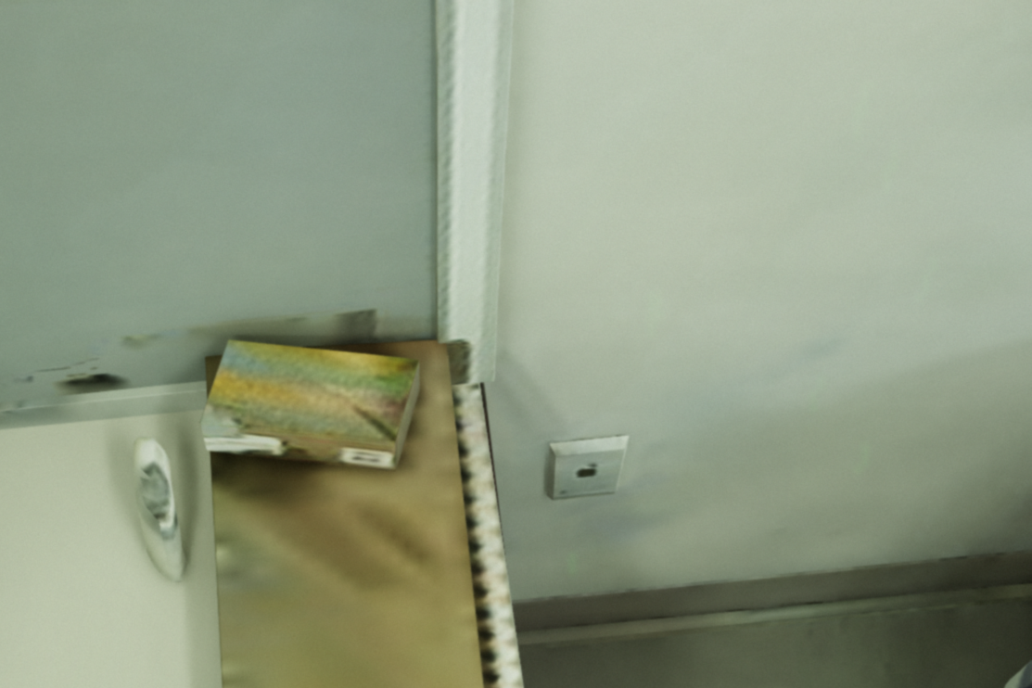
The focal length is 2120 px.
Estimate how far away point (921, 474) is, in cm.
214.9
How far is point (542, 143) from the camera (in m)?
1.52
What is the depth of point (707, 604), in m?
2.42
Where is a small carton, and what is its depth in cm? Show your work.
Position in the image: (292, 384)
Endpoints: (209, 394), (412, 416)
Size in pixels = √((412 - 209)² + (416 - 394)²) = 204 px
Physical size ≈ 15.6 cm
Distance = focal length × physical size / size in pixels = 2120 × 15.6 / 204 = 162.1 cm
